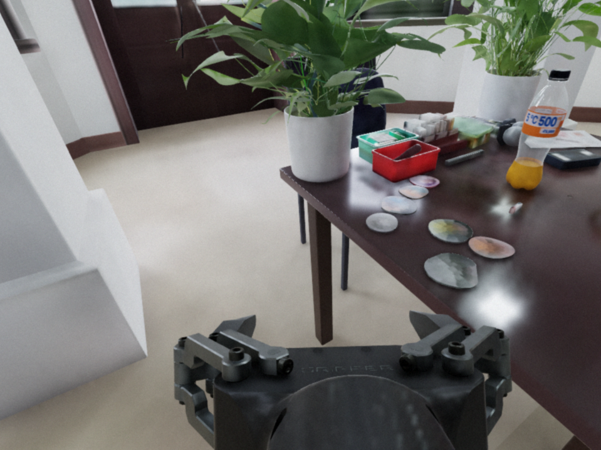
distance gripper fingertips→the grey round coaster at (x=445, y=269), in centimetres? 33.2
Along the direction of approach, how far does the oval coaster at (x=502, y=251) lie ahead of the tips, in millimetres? 298
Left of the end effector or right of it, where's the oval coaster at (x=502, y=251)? right
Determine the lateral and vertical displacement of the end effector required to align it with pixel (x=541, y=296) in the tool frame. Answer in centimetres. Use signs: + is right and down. [30.9, 4.1]
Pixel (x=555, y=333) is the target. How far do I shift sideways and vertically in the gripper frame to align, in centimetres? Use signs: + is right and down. [29.0, 7.6]
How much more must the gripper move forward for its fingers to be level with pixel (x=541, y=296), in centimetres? 22.4
